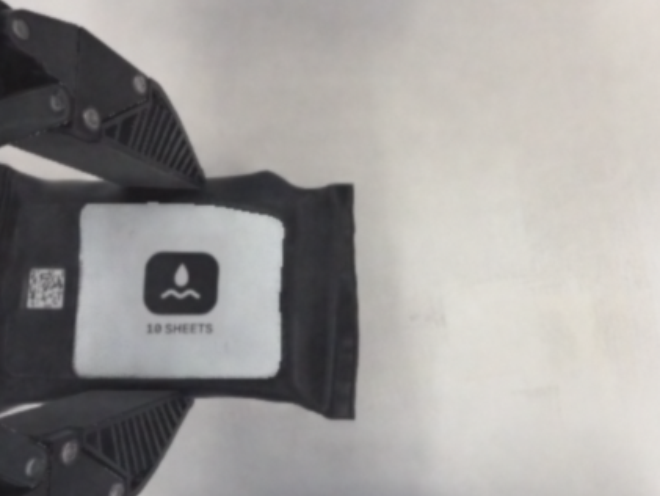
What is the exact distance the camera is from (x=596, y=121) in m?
0.256

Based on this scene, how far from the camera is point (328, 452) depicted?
242 mm

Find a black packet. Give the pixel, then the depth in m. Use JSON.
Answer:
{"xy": [115, 264], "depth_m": 0.172}

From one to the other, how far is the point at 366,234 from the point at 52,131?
15.0 centimetres

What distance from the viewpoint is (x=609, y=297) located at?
248mm

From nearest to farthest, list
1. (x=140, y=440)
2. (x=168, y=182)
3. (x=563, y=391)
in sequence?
(x=140, y=440) → (x=168, y=182) → (x=563, y=391)

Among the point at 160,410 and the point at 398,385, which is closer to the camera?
the point at 160,410

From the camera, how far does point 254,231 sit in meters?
0.180

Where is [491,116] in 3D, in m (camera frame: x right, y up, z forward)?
(0.080, 0.064, 0.256)

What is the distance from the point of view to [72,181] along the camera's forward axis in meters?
0.190

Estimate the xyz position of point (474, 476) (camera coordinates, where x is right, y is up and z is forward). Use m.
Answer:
(0.068, -0.106, 0.241)

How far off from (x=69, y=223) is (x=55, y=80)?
0.219 ft

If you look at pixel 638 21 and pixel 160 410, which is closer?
pixel 160 410

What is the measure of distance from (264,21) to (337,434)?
198 millimetres

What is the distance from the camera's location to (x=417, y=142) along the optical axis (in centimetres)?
25.5

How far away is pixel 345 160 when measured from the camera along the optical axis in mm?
254

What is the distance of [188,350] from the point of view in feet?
0.553

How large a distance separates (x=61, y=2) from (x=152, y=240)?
159 mm
